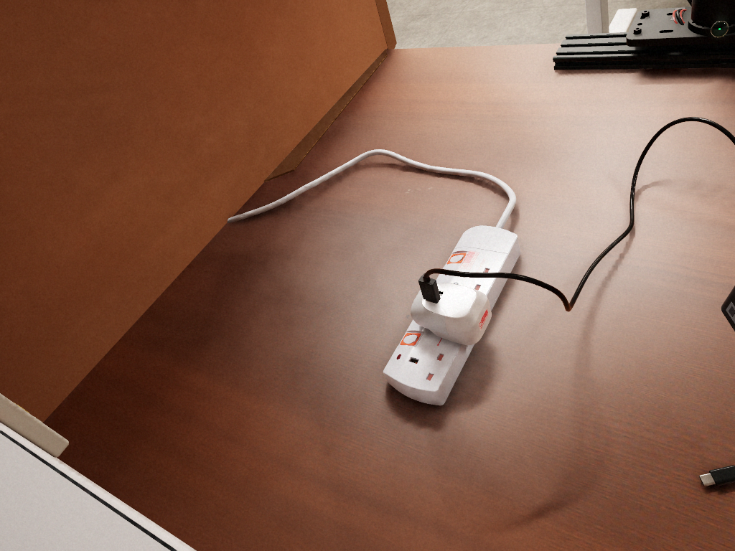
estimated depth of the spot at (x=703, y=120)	58.5 centimetres.
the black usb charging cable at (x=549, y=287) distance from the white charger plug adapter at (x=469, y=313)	8.9 centimetres.
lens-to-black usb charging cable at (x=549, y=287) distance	46.0 centimetres.
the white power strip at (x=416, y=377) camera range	54.2 centimetres.
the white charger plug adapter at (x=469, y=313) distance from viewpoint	53.0 centimetres.
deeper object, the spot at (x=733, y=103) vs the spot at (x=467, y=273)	The spot at (x=733, y=103).
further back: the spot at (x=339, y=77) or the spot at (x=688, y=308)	The spot at (x=339, y=77).
